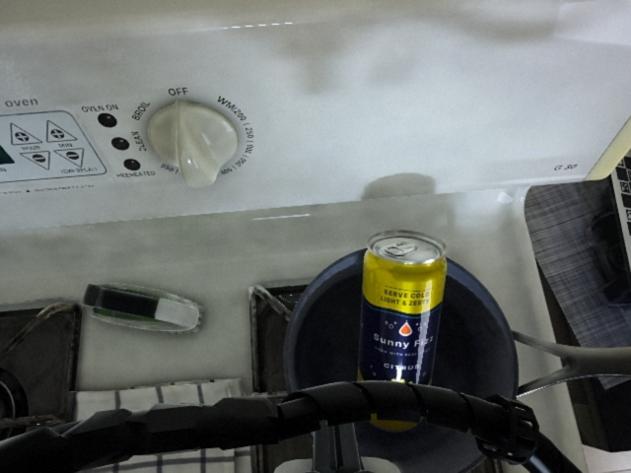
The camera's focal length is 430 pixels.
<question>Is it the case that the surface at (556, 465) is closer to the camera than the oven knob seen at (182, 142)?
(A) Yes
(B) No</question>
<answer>(A) Yes</answer>
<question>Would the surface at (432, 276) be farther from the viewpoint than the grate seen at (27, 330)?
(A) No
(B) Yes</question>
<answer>(A) No</answer>
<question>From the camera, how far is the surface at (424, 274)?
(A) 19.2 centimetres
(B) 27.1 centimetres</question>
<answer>(B) 27.1 centimetres</answer>
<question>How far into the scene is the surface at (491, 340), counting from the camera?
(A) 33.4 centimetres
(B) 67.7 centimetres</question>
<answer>(A) 33.4 centimetres</answer>
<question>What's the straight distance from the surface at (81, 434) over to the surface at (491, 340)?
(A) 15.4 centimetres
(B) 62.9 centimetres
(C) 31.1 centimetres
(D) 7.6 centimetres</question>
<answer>(C) 31.1 centimetres</answer>
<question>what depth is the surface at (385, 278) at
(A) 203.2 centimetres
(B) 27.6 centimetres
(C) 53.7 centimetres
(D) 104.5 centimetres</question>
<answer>(B) 27.6 centimetres</answer>
